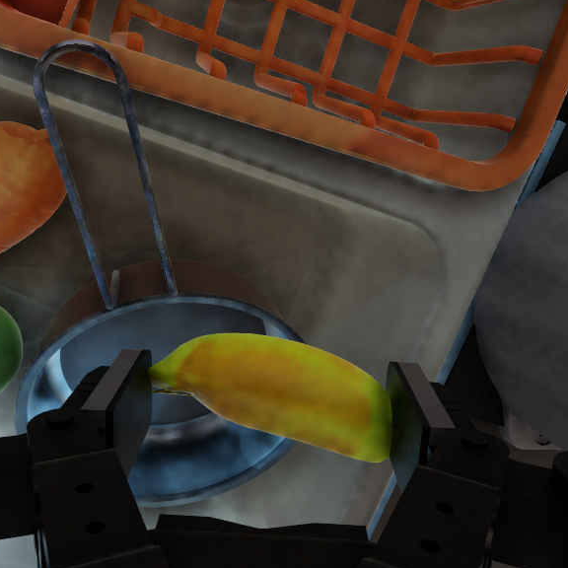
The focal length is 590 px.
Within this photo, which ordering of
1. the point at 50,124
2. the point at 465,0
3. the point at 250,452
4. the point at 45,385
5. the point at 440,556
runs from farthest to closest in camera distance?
the point at 250,452 → the point at 45,385 → the point at 465,0 → the point at 50,124 → the point at 440,556

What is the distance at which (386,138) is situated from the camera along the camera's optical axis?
0.151 meters

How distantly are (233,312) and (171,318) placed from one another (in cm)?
2.2

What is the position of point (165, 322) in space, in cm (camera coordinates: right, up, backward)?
(-4.2, -1.4, -20.7)

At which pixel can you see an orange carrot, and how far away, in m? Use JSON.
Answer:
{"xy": [4, 200], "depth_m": 0.168}

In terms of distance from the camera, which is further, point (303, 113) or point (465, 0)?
point (465, 0)

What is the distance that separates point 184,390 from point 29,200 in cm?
7.7

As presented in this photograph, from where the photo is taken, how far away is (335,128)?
14.6cm

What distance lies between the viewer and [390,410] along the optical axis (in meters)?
0.147

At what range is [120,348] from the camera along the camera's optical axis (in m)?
0.209

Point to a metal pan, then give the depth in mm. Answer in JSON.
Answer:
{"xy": [113, 302], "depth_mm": 166}

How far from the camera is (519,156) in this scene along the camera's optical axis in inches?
6.44

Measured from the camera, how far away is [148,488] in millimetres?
221

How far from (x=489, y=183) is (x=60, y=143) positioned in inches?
4.40

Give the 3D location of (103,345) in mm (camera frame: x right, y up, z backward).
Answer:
(-64, -22, -206)

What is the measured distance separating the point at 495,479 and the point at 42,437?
0.257 feet

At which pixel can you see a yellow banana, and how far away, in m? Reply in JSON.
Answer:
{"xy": [362, 420], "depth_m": 0.139}

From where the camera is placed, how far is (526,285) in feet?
0.902

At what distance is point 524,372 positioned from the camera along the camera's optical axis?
0.942 ft
